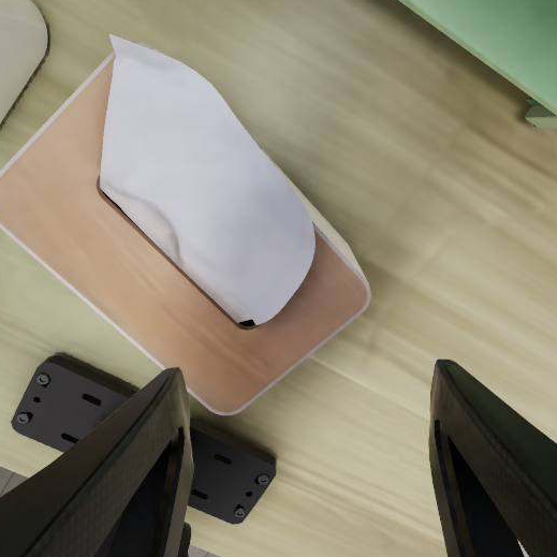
Tell me how far into the scene the tissue box located at [3, 31] sits, measured from the camera. A rough figure will do.
Around 25 cm

What's the distance from my viewpoint to the orange wooden lid located at [200, 339]? A rough figure will do.
Around 26 cm

depth from camera for the white tissue located at [192, 144]
A rough figure will do.
Around 21 cm

Need the closer of the spot at [552, 276] and the spot at [387, 50] to the camera.
The spot at [387, 50]

